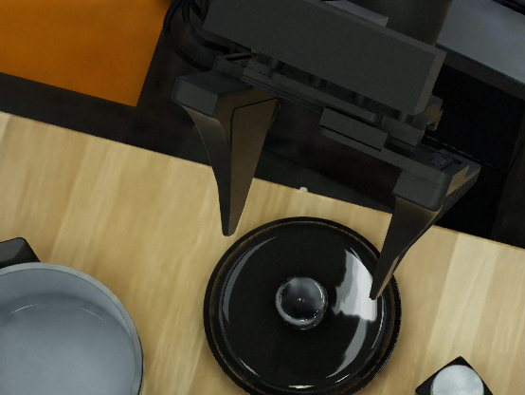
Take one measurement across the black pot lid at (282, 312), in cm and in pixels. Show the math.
Physical span ≈ 12.2 cm
Opposite edges: (202, 312), (401, 312)
Span in pixels = 401 - 202 = 199 px
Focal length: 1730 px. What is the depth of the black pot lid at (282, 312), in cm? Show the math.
Distance from the camera = focal length · physical span / span in pixels = 1730 · 12.2 / 199 = 106.1 cm
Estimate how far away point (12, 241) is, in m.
1.025
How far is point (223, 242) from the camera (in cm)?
108.6
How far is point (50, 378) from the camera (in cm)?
105.6
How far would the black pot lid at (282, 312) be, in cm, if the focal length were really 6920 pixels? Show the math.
Distance from the camera = focal length · physical span / span in pixels = 6920 · 12.2 / 199 = 424.2 cm
